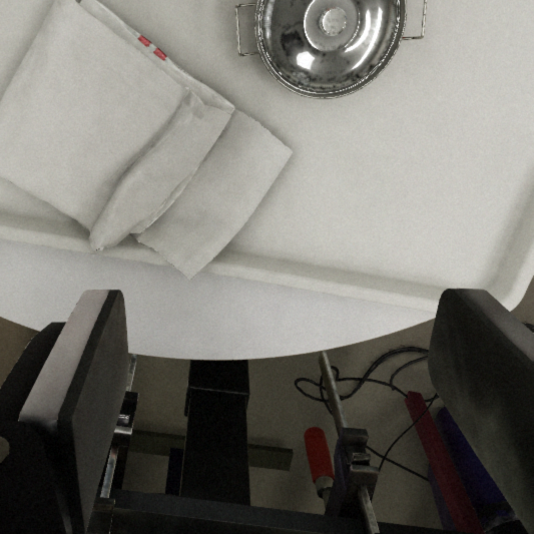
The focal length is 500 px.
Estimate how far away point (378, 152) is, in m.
0.402
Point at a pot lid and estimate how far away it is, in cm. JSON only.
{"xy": [316, 21], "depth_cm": 32.2}
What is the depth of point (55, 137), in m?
0.378
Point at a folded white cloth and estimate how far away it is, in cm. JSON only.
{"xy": [105, 162], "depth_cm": 39.0}
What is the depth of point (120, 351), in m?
0.094
